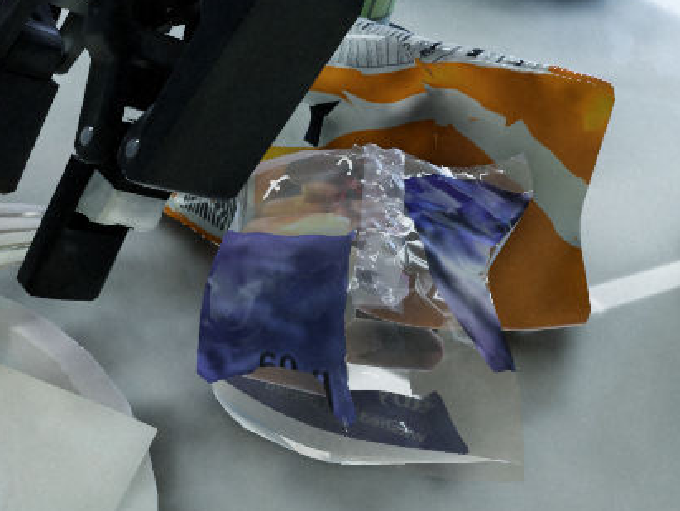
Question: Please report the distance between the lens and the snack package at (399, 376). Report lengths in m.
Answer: 0.237 metres

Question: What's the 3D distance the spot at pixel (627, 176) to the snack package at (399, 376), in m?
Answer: 0.214 metres

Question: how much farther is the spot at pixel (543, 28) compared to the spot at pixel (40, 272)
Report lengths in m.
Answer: 0.309 metres

